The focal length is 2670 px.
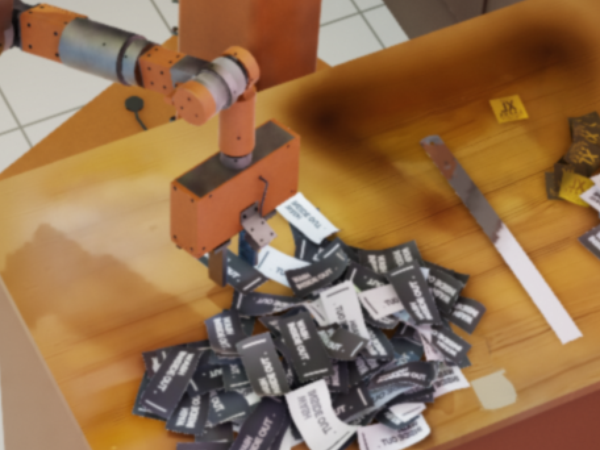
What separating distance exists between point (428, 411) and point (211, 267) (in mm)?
293

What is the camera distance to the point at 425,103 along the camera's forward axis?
327.2 centimetres

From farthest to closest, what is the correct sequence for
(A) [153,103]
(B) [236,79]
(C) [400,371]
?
1. (A) [153,103]
2. (C) [400,371]
3. (B) [236,79]

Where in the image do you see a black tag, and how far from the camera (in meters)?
[246,275], 3.038 meters

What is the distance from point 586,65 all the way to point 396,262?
0.405 meters

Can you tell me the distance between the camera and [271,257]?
3110 millimetres

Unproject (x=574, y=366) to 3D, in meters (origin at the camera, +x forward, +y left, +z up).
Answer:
(3.039, -0.312, -0.161)

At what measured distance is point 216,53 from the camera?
3.433m

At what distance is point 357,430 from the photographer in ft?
9.665

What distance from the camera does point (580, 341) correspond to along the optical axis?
306.2 cm

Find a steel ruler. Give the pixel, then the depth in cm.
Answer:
[548, 307], 308.5 cm

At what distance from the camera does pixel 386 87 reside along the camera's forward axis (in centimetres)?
328.5

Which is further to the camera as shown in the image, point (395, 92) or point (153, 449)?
point (395, 92)

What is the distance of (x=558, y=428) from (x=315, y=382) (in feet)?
1.092

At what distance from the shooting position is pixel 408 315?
3.050 metres

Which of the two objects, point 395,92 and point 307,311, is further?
point 395,92

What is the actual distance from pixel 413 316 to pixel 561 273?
19.9 centimetres

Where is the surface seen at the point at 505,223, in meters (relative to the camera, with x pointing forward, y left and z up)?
(3.163, -0.244, 0.002)

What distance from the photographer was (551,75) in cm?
331.0
